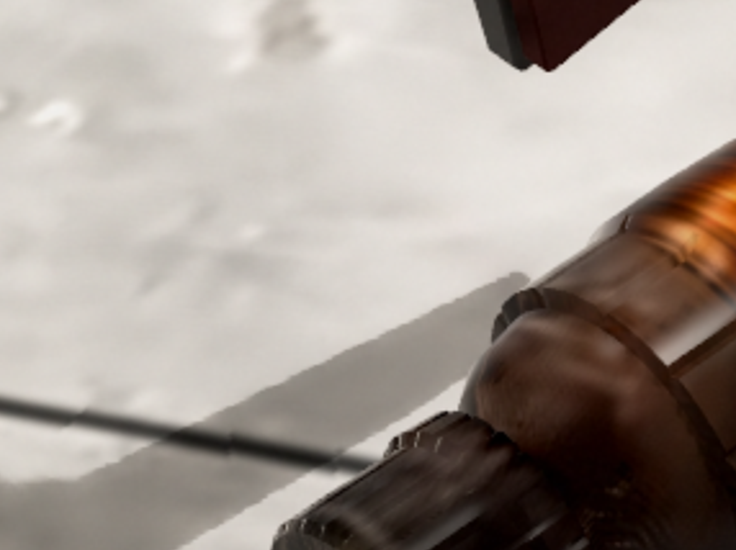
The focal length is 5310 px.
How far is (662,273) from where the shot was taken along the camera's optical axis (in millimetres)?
455

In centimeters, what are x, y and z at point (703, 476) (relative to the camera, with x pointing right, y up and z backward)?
(2.8, -1.7, -44.9)

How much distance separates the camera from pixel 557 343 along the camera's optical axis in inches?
17.83

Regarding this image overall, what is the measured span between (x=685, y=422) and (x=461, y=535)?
22mm

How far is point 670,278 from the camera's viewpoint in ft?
1.488

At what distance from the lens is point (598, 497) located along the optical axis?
0.449 metres

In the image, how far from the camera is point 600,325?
45.2cm

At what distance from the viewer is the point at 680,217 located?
459 mm

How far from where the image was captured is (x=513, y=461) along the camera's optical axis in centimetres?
44.6

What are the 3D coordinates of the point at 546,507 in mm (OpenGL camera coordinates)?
(15, -20, -445)

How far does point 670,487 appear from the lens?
0.448 metres

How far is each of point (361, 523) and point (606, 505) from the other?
0.85 inches
